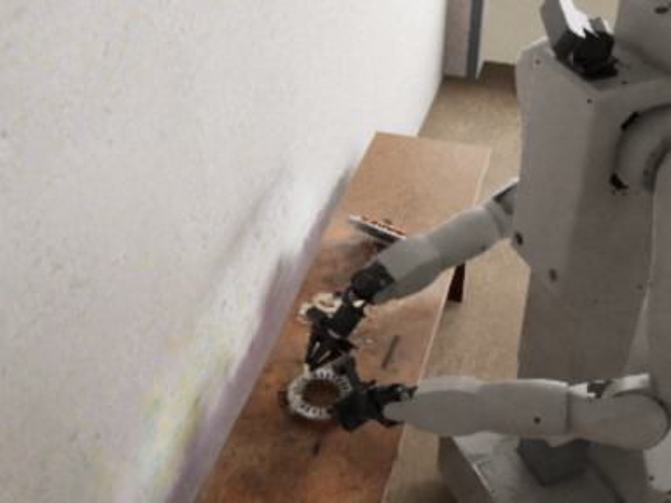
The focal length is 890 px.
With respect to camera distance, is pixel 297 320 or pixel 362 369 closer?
pixel 362 369

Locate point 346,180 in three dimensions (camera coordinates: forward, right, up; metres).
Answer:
(2.762, 0.035, 0.219)

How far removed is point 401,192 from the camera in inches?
100.41

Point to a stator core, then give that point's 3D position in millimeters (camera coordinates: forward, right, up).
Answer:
[320, 420], at (1855, -31, -350)

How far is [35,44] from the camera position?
44.41 inches

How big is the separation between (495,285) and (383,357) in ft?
3.541

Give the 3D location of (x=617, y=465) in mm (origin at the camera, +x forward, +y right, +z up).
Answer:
(2012, 645, -489)

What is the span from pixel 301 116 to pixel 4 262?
3.836 ft

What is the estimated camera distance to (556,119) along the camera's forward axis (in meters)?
1.493

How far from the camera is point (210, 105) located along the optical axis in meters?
1.671

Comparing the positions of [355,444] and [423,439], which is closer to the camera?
[355,444]

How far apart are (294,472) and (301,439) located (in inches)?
3.34

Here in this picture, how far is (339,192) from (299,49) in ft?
2.209

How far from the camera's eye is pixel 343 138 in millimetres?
2634

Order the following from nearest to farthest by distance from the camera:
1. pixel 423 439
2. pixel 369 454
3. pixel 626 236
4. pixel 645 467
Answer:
pixel 626 236 → pixel 369 454 → pixel 645 467 → pixel 423 439

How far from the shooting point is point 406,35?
3238mm

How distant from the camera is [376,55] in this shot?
2.851 meters

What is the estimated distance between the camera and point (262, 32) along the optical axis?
1.863m
